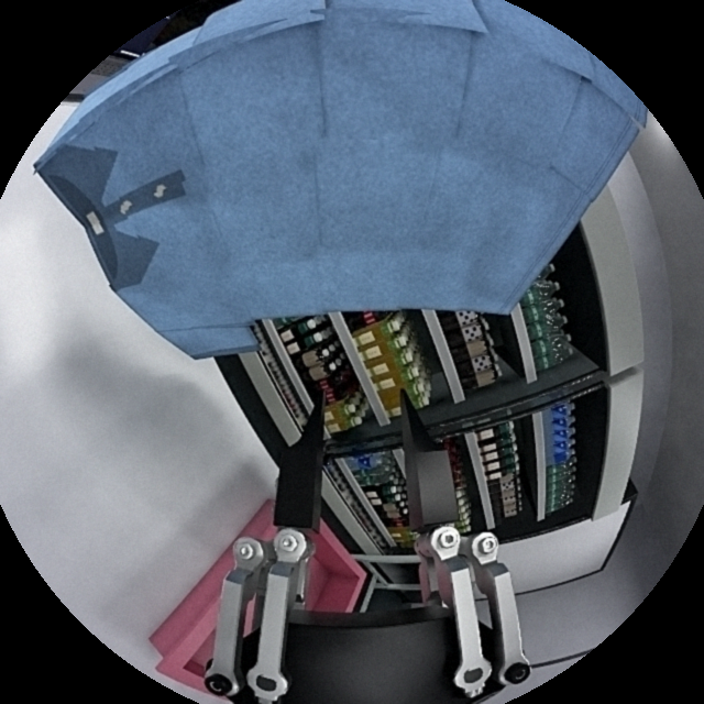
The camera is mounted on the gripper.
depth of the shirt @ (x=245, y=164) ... 128 millimetres
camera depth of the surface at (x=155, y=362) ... 302 millimetres
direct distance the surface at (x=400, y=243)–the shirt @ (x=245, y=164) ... 127 millimetres
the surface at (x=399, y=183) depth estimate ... 147 millimetres
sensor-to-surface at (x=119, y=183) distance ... 108 millimetres
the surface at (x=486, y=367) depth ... 1010 millimetres
